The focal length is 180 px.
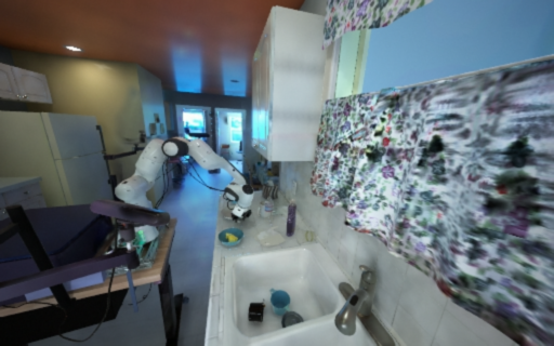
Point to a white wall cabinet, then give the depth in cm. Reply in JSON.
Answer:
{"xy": [269, 27], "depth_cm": 90.0}

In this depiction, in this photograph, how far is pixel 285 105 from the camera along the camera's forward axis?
98.8 centimetres

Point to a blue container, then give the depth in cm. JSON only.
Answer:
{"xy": [284, 301], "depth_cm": 90.6}

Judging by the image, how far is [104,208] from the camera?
1.250 feet

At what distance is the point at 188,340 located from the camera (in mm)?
1349

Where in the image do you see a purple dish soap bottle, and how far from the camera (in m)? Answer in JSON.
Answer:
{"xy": [289, 230], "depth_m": 1.115}

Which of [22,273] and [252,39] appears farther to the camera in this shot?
[252,39]

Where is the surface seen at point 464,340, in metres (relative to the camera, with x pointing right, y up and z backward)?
(0.455, -0.405, -0.432)

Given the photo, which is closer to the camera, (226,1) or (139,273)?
(139,273)

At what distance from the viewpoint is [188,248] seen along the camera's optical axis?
2336 millimetres

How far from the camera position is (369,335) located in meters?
0.608

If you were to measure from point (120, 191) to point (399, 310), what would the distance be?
4.196ft

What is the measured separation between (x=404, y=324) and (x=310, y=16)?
135.6 cm

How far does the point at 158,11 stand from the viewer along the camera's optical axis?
1.418 meters

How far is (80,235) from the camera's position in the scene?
85.6 centimetres

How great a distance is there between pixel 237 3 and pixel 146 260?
1.758m

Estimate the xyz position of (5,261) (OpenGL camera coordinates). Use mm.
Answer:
(-1034, -336, -680)

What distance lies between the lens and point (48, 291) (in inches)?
29.09

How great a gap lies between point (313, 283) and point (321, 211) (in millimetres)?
392

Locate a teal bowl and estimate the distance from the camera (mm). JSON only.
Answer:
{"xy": [222, 236], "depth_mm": 1076}

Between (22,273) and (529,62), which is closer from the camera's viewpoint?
(529,62)
